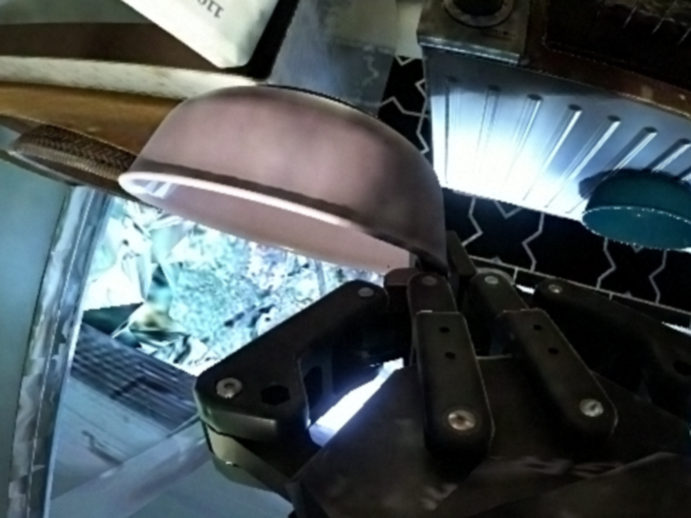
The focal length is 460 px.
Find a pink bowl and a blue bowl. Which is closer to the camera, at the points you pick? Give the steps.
Pink bowl: pixel (253, 146), depth ≈ 10.8 cm
Blue bowl: pixel (671, 208), depth ≈ 27.6 cm
Depths: 10.8 < 27.6
Closer to the camera: pink bowl
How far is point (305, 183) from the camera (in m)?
0.11
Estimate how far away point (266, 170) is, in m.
0.10
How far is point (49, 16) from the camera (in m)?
0.47
